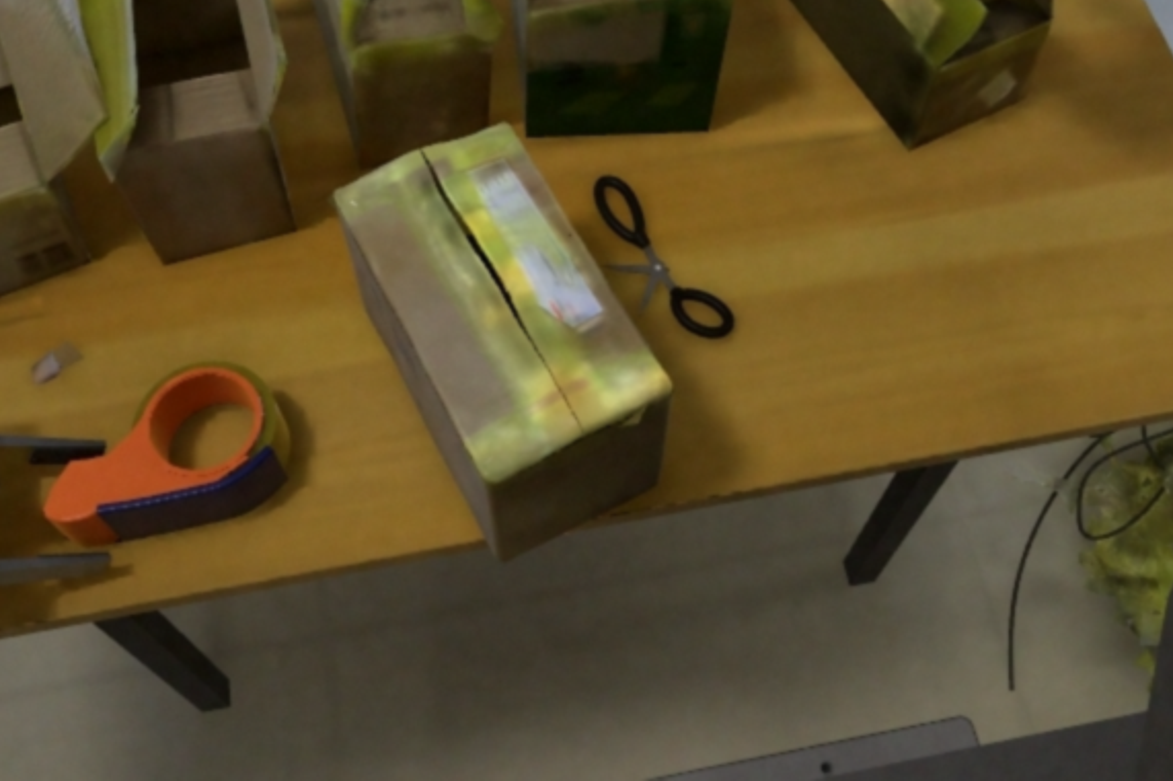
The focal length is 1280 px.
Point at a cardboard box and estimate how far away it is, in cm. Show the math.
Pixel: (461, 270)
Edges: (414, 150), (605, 512)
Span in pixels = √((605 - 414)² + (512 - 150)²) = 409 px
True span ≈ 27.6 cm
Distance = focal length · true span / span in pixels = 1280 · 27.6 / 409 = 86.4 cm
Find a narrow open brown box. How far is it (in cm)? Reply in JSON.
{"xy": [440, 46], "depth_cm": 94.2}
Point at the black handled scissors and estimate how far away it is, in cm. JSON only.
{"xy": [617, 183], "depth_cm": 102.0}
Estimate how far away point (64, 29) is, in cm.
90.6
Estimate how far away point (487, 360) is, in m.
0.771
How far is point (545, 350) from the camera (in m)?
0.775
